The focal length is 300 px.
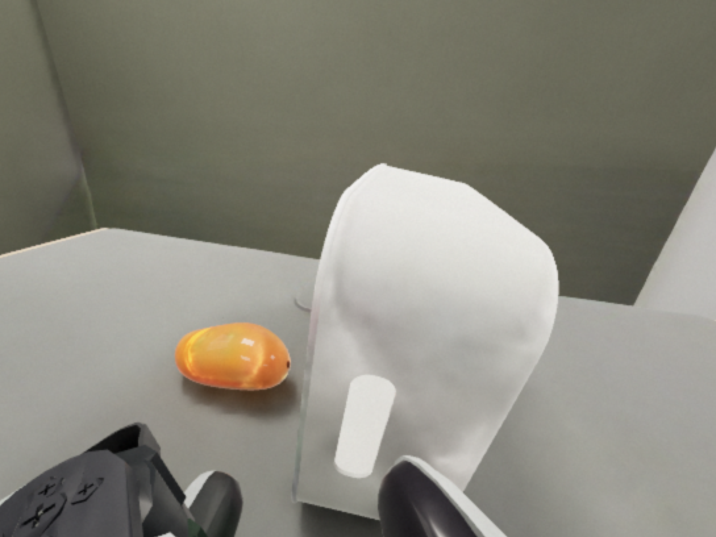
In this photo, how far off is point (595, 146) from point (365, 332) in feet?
3.83

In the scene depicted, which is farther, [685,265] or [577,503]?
[685,265]

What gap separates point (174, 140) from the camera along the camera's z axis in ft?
3.92

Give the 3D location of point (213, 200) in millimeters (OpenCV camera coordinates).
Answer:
(-634, -286, 1260)

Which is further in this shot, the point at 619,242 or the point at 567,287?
the point at 567,287

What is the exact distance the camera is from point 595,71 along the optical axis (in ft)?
3.02

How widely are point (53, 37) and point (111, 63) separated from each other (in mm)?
269

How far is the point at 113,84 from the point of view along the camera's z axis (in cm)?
115.5

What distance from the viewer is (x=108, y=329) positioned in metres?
0.33

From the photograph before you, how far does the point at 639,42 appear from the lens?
0.89m

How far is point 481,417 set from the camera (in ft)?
0.42

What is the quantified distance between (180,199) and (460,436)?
147.6 centimetres

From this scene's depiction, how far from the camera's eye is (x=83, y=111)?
1.22 m

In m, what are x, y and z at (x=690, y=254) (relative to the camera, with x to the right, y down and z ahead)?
(1.129, -0.038, 1.151)

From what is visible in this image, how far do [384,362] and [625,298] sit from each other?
1.34 m

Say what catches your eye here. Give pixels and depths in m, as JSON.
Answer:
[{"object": "orange mango", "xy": [229, 359], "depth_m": 0.244}, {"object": "white box", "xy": [400, 373], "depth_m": 0.122}]

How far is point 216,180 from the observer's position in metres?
1.23

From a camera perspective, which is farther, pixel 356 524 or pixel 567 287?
pixel 567 287
